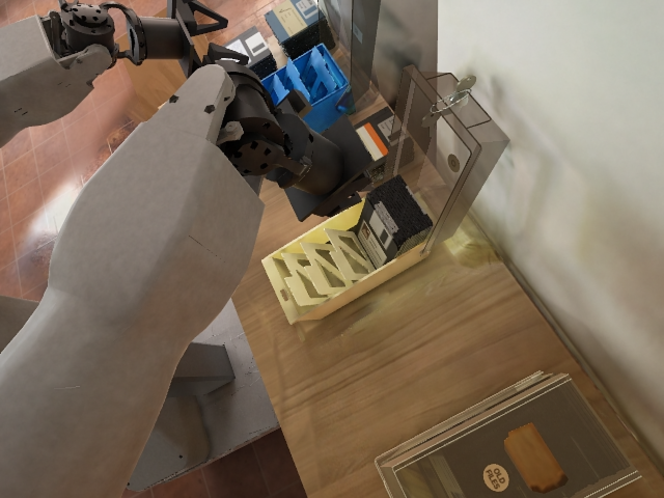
Input: Which is further into the scene, pixel 110,295 or the black floppy disk at 372,244?
Output: the black floppy disk at 372,244
Input: distance from camera to the yellow plastic disk rack at 320,276?
Output: 54.8 centimeters
Input: How far back from the lens is pixel 97,342?
Output: 20.9 centimeters
Input: What's the range from the camera to pixel 137,182?
Output: 23.2 centimeters
Input: Which is farther out, pixel 66,472 or pixel 251,32?
Output: pixel 251,32
Input: Which has the larger depth value, pixel 215,211 or pixel 527,424?
Output: pixel 527,424
Input: How far are the black floppy disk at 372,244 and the yellow plastic disk rack at 320,276 from each other?
Output: 9.7 centimeters
Input: Checking: how far is pixel 251,32 from pixel 527,424?
Output: 80.2 centimeters
